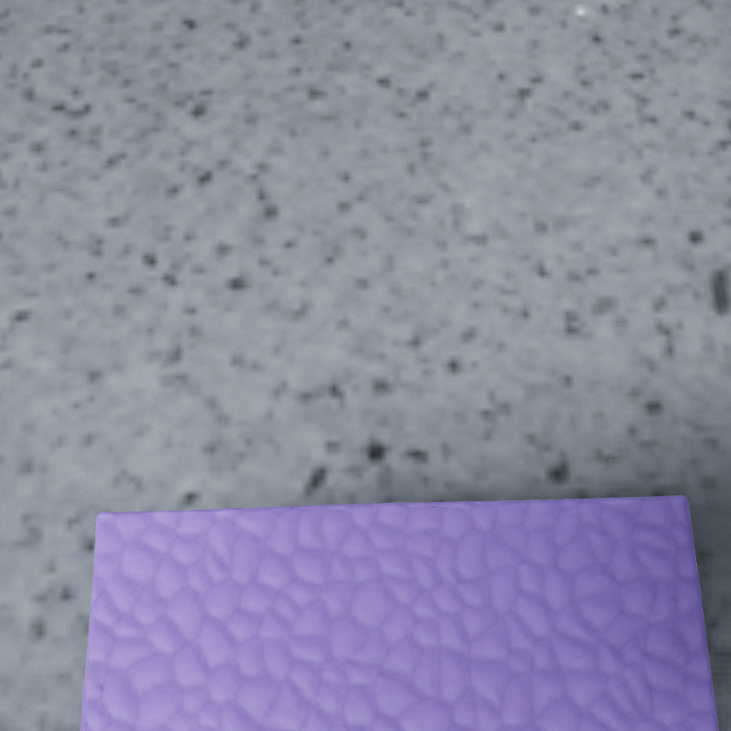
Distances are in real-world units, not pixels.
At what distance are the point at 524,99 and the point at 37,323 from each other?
0.305 ft

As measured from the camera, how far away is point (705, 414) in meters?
0.20

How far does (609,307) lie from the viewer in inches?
8.32

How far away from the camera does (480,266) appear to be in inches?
8.47

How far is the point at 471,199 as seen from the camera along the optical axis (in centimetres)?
22.1

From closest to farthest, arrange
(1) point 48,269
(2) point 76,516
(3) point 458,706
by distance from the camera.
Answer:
(3) point 458,706, (2) point 76,516, (1) point 48,269

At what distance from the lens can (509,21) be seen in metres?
0.24

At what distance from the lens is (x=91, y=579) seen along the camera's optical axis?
7.53 inches

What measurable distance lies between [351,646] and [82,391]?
3.77 inches

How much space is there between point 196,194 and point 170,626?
0.368ft

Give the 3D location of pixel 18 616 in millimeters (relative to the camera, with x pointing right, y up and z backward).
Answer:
(-51, -37, -189)

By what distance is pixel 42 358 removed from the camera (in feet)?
0.68

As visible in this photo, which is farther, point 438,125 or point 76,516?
point 438,125

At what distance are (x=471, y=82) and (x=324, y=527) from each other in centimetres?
12.5

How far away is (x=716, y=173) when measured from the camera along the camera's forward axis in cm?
22.3

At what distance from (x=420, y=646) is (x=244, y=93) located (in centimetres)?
13.5

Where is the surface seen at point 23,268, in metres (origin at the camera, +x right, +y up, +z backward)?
(-0.057, 0.016, -0.216)

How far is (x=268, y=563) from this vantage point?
12.8cm

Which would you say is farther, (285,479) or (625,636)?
(285,479)

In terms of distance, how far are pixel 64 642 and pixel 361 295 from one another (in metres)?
0.07

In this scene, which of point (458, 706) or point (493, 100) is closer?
point (458, 706)

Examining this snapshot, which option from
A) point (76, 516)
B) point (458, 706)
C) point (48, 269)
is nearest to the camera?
point (458, 706)

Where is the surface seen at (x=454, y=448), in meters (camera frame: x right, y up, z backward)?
(0.014, -0.013, -0.200)
